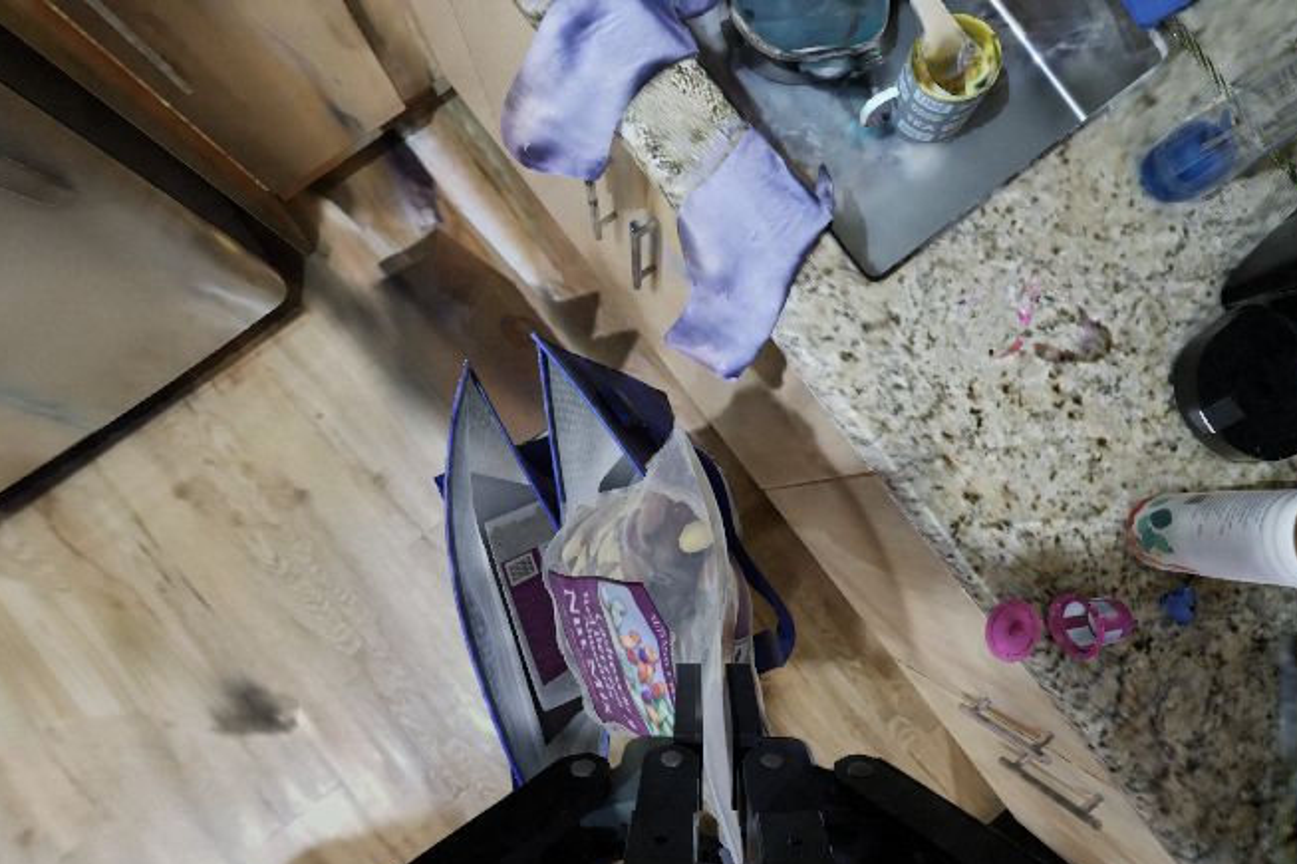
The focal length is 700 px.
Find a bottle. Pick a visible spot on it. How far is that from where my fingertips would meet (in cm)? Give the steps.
Where the fingertips would meet: at (714, 690), depth ≈ 19.8 cm
Bottle: at (1204, 525), depth ≈ 50.9 cm
Forward = object depth - fingertip depth = 50.9 - 19.8 = 31.1 cm
Right of the fingertips ≈ 36.9 cm
Down from the fingertips ≈ -2.5 cm
Distance = sqrt(forward^2 + right^2 + down^2) = sqrt(31.1^2 + 36.9^2 + (-2.5)^2) = 48.3 cm
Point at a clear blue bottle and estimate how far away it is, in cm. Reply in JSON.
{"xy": [1190, 175], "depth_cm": 56.9}
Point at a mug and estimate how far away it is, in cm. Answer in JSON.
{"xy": [918, 114], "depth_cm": 69.8}
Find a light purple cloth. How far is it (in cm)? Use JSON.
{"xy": [598, 60], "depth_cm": 57.9}
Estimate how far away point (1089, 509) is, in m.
0.59
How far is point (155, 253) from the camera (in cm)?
103.1
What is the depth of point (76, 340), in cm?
107.2
